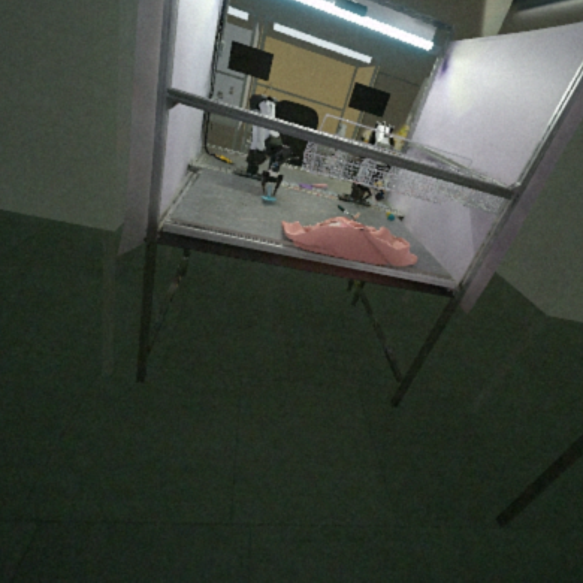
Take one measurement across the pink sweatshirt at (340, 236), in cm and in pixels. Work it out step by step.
Real size ≈ 49.7 cm
Edge pixels: (281, 223), (409, 252)
Apparent size = √((409 - 281)² + (252 - 223)²) = 131 px
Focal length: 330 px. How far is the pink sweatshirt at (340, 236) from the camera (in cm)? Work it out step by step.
Depth = focal length × real size / apparent size = 330 × 49.7 / 131 = 125.2 cm
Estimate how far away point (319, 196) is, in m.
1.854
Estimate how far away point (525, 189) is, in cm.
116.8
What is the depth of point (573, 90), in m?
1.028
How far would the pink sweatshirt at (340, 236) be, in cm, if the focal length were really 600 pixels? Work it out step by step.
Depth = focal length × real size / apparent size = 600 × 49.7 / 131 = 227.6 cm
